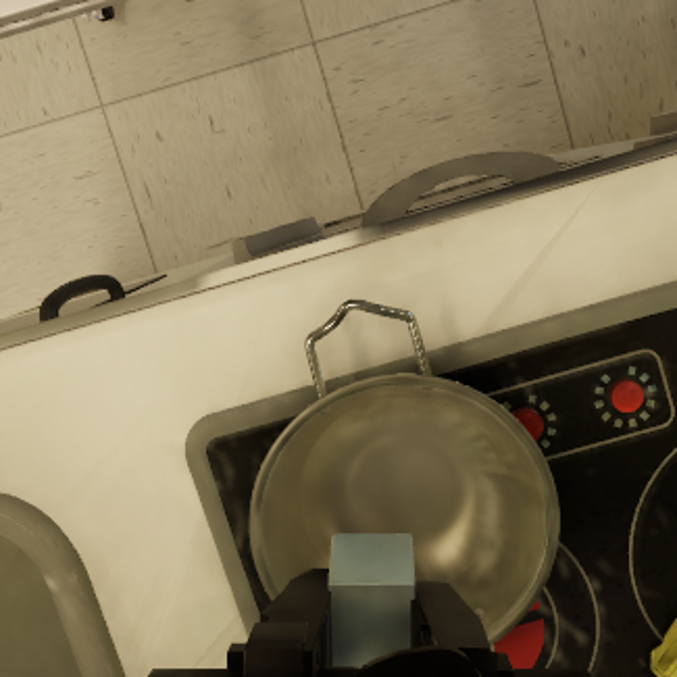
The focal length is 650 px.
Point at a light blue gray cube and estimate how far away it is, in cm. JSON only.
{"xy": [369, 615], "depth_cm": 17.0}
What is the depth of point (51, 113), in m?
0.90
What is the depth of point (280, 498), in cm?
21.8
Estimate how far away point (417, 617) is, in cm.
15.6
